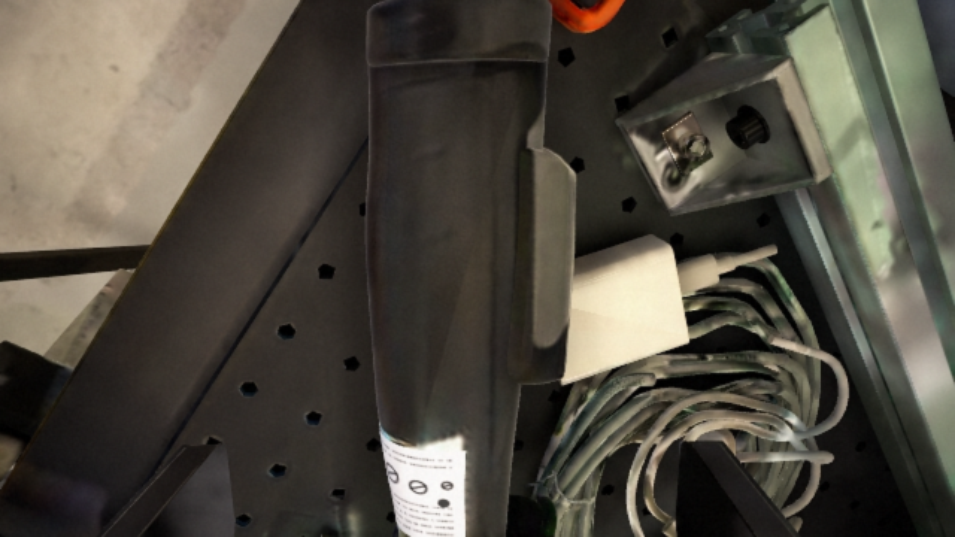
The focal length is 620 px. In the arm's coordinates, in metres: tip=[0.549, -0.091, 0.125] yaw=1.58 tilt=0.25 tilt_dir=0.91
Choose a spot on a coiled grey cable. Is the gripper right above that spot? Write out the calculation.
Coiled grey cable: pixel (773, 469)
Where the gripper would land: (437, 371)
Error right in the image ~ 0.147 m
Error up in the image ~ -0.087 m
Image right, in the arm's axes = (cos(yaw), sin(yaw)) = (cos(1.58), sin(1.58)) = (-0.009, 1.000)
Image up, in the arm's axes = (-sin(yaw), cos(yaw)) = (-1.000, -0.009)
Move = error right * image right + error up * image up = 0.147 * (-0.009, 1.000) + (-0.087) * (-1.000, -0.009) = (0.086, 0.148) m
New position = tip + move = (0.549, -0.091) + (0.086, 0.148) = (0.635, 0.057) m
Length of the move = sqrt(0.086**2 + 0.148**2) = 0.171 m
Lined up (within 0.02 m)? 0.171 >= 0.02, so no
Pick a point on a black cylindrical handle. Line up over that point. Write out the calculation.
Black cylindrical handle: pixel (452, 173)
Where the gripper would land: (437, 371)
Error right in the image ~ 0.005 m
Error up in the image ~ 0.053 m
Image right, in the arm's axes = (cos(yaw), sin(yaw)) = (cos(1.58), sin(1.58)) = (-0.009, 1.000)
Image up, in the arm's axes = (-sin(yaw), cos(yaw)) = (-1.000, -0.009)
Move = error right * image right + error up * image up = 0.005 * (-0.009, 1.000) + 0.053 * (-1.000, -0.009) = (-0.053, 0.005) m
New position = tip + move = (0.549, -0.091) + (-0.053, 0.005) = (0.496, -0.086) m
Length of the move = sqrt((-0.053)**2 + 0.005**2) = 0.053 m
Lined up before the move (within 0.02 m)? 0.053 >= 0.02, so no
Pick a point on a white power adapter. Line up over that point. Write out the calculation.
White power adapter: pixel (642, 311)
Where the gripper would land: (437, 371)
Error right in the image ~ 0.074 m
Error up in the image ~ -0.002 m
Image right, in the arm's axes = (cos(yaw), sin(yaw)) = (cos(1.58), sin(1.58)) = (-0.009, 1.000)
Image up, in the arm's axes = (-sin(yaw), cos(yaw)) = (-1.000, -0.009)
Move = error right * image right + error up * image up = 0.074 * (-0.009, 1.000) + (-0.002) * (-1.000, -0.009) = (0.001, 0.074) m
New position = tip + move = (0.549, -0.091) + (0.001, 0.074) = (0.550, -0.017) m
Length of the move = sqrt(0.001**2 + 0.074**2) = 0.074 m
Lined up before the move (within 0.02 m)? 0.074 >= 0.02, so no
